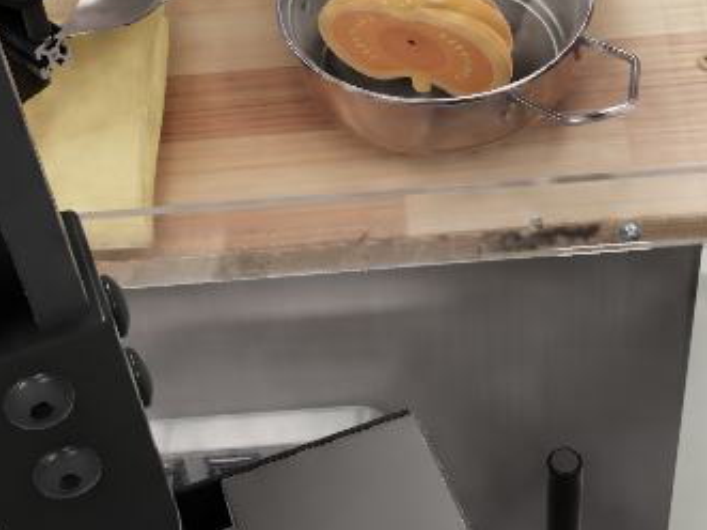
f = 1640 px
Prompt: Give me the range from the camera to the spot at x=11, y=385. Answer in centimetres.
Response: 20.4 cm

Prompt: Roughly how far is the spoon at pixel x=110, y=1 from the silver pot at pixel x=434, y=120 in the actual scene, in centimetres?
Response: 11.9 cm

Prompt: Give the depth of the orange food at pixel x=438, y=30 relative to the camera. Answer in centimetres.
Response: 48.6 cm

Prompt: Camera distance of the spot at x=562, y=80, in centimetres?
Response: 50.4 cm

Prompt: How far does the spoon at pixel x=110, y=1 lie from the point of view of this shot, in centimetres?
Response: 52.8 cm

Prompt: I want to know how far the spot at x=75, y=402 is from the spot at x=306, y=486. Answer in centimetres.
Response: 6.2 cm

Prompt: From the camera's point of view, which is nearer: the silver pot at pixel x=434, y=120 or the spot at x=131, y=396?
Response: The spot at x=131, y=396

